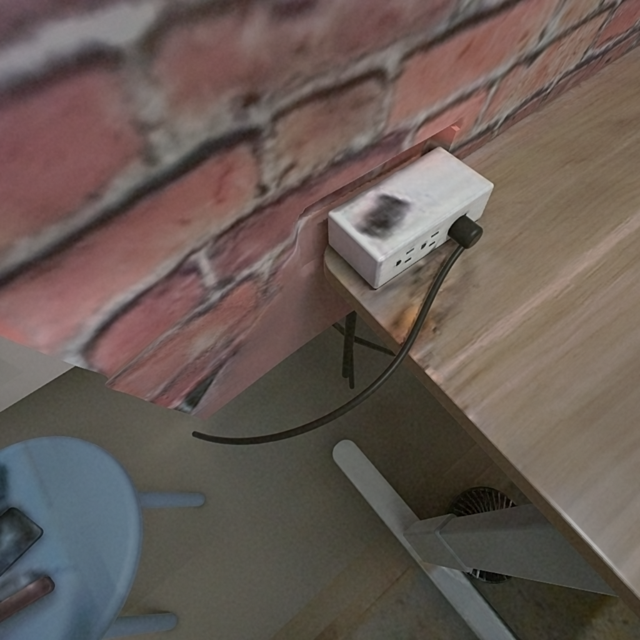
How much further away from here is the white power strip box located at (424, 214) than pixel (564, 491)?
Looks like 6.5 cm.
What is the depth value of pixel (631, 334)?
Maybe 34.8 cm.
Between pixel (519, 133) and pixel (529, 14), what's closest to the camera?
I'd say pixel (529, 14).
Could you figure out which of pixel (335, 399) and pixel (240, 537) is farther away?
Pixel (335, 399) is the more distant one.
Estimate how far from the lens pixel (417, 434) is.
116.5 cm, roughly.
